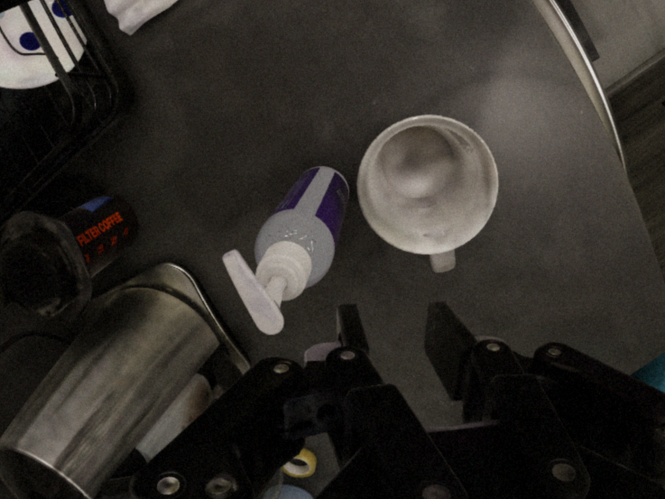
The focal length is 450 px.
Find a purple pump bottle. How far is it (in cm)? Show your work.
Position in the image: (309, 226)
Edge pixels: (267, 219), (324, 275)
Apparent size = sqrt((324 - 267)^2 + (275 - 219)^2) = 80 px
Real size: about 4.6 cm
Distance = focal length * real size / apparent size = 450 * 4.6 / 80 = 25.9 cm
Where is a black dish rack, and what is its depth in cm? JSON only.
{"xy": [20, 162], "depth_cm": 40.6}
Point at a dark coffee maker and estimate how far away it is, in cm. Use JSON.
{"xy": [91, 237], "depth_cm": 35.2}
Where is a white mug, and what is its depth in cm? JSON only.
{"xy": [401, 194], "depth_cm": 36.6}
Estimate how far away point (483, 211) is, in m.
0.28
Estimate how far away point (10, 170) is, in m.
0.41
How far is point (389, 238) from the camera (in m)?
0.29
